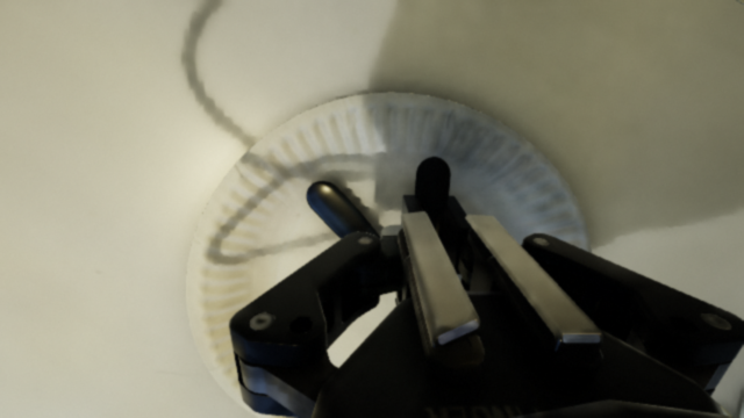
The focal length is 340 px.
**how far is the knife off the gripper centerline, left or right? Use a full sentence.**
The lateral offset of the knife from the gripper fingertips is 45 millimetres to the left.

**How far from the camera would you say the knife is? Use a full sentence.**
From where the picture was taken, the knife is about 184 millimetres away.

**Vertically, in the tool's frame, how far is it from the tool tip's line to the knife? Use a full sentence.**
Aligning the fingers with the knife, as seen in the wrist camera, takes a vertical move of 6 millimetres down.

